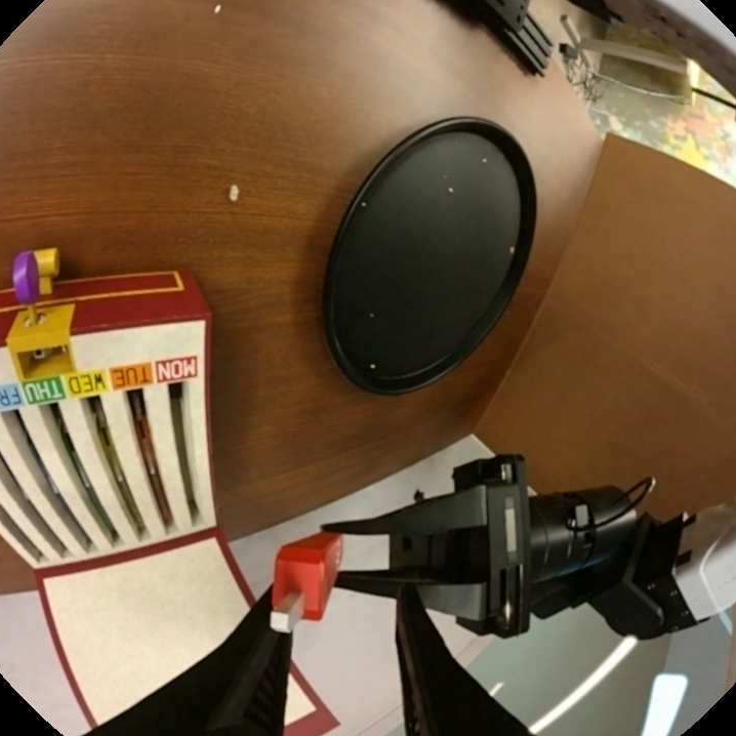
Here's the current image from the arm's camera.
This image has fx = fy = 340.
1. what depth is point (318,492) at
0.532 metres
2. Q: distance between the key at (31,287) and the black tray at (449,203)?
0.367 metres
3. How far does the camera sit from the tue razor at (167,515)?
0.244 metres
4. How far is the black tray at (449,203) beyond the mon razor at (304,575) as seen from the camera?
0.264 metres
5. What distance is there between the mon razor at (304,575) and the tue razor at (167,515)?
0.262 metres
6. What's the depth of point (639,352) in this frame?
0.514 metres
